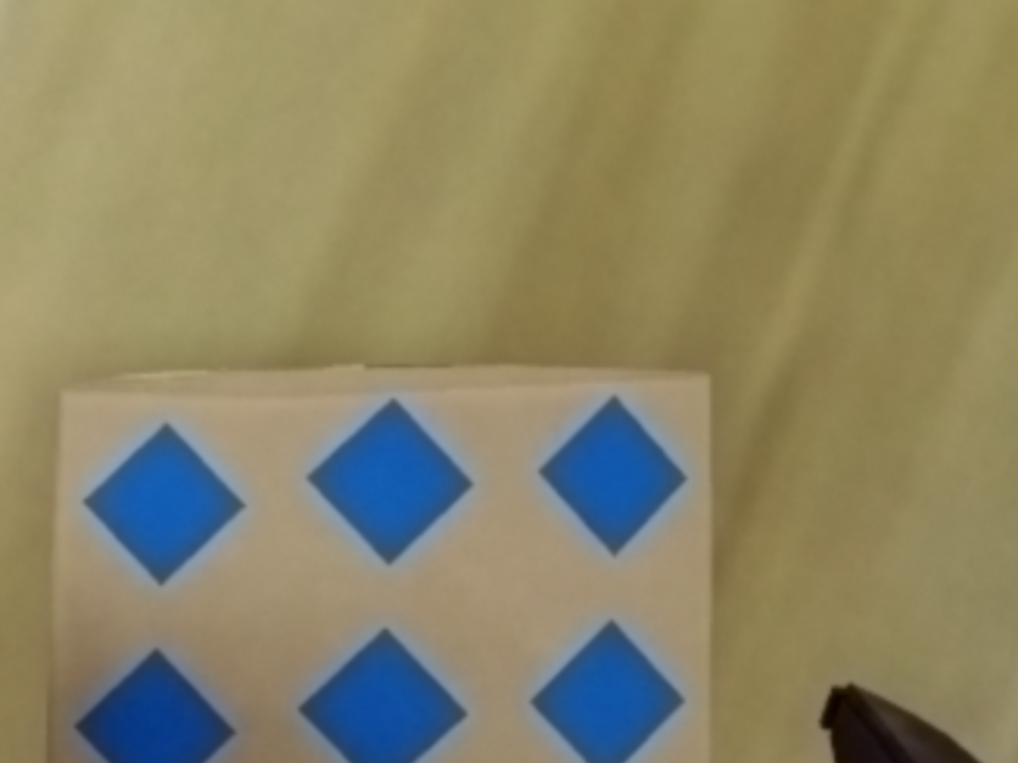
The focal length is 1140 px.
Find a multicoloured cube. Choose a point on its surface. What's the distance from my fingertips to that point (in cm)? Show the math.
Where the fingertips would meet: pixel (376, 706), depth ~ 10.4 cm
Multicoloured cube: pixel (446, 714), depth ~ 9.2 cm
Forward = object depth - fingertip depth = 9.2 - 10.4 = -1.2 cm
Right of the fingertips ~ 0.6 cm
Down from the fingertips ~ -0.2 cm
Distance = sqrt(forward**2 + right**2 + down**2) = sqrt((-1.2)**2 + 0.6**2 + (-0.2)**2) = 1.4 cm
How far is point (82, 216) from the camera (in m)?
0.152
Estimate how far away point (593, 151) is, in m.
0.152
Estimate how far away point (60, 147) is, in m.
0.152
